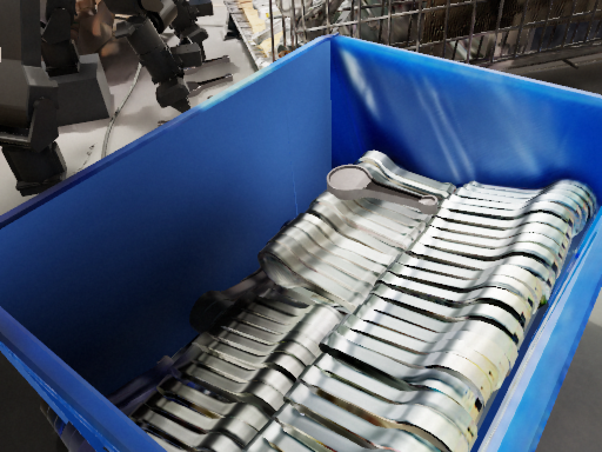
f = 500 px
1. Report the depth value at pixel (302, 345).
50.1 centimeters.
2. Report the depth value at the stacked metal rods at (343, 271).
55.7 centimeters.
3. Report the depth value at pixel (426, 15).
81.5 centimeters.
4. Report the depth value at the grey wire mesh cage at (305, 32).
72.4 centimeters.
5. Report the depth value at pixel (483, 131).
60.1 centimeters.
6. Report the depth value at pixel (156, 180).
51.0 centimeters.
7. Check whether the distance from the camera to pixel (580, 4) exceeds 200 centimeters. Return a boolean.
False
